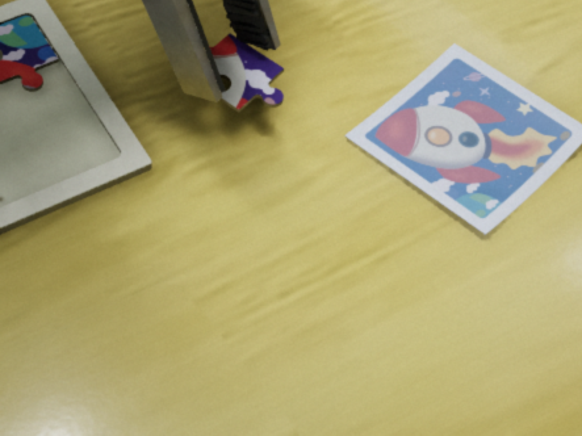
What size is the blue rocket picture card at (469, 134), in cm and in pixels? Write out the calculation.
Real size ≈ 7.6 cm
Opposite edges: (403, 88), (542, 185)
Apparent size = √((542 - 403)² + (185 - 88)²) = 169 px
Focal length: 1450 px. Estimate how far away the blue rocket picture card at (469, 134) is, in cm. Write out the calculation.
Depth = focal length · real size / apparent size = 1450 · 7.6 / 169 = 65.2 cm
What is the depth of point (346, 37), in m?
0.663
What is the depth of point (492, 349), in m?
0.566
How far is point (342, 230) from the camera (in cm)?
59.6
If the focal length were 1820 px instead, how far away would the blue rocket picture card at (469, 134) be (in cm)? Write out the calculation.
Depth = focal length · real size / apparent size = 1820 · 7.6 / 169 = 81.8 cm
